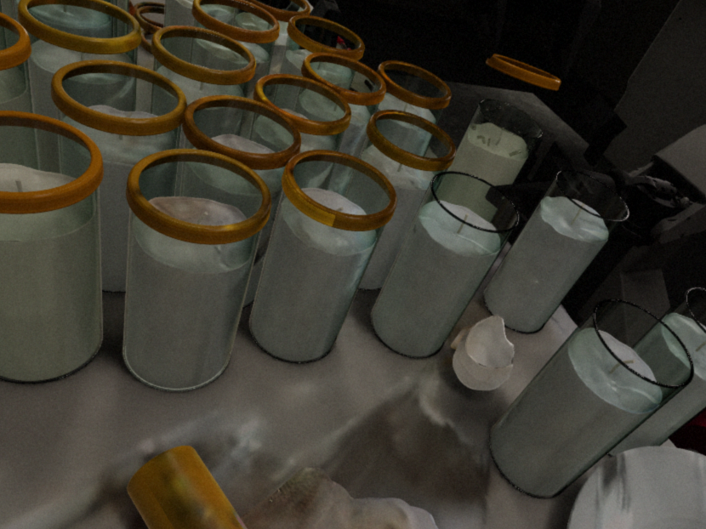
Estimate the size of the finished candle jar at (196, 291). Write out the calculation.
Actual size ≈ 15.5 cm
Edge pixels: (194, 389), (199, 149)
Size in the image = √((199 - 194)² + (389 - 149)²) = 240 px
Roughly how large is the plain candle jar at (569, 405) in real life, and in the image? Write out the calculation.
Actual size ≈ 15.7 cm
Edge pixels: (497, 468), (665, 324)
Size in the image = √((665 - 497)² + (468 - 324)²) = 221 px
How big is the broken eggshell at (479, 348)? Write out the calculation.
Actual size ≈ 5.2 cm
Edge pixels: (471, 327), (496, 387)
Size in the image = √((496 - 471)² + (387 - 327)²) = 65 px
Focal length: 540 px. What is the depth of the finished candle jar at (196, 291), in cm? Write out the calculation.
Depth = focal length · actual size / size in the image = 540 · 15.5 / 240 = 34.9 cm
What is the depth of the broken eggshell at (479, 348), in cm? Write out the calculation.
Depth = focal length · actual size / size in the image = 540 · 5.2 / 65 = 43.2 cm
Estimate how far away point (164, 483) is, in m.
0.274
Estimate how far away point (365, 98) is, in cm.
44.3
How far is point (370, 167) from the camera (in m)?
0.363
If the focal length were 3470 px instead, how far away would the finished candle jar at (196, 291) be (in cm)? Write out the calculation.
Depth = focal length · actual size / size in the image = 3470 · 15.5 / 240 = 224.1 cm
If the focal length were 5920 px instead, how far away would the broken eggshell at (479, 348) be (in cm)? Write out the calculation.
Depth = focal length · actual size / size in the image = 5920 · 5.2 / 65 = 473.6 cm
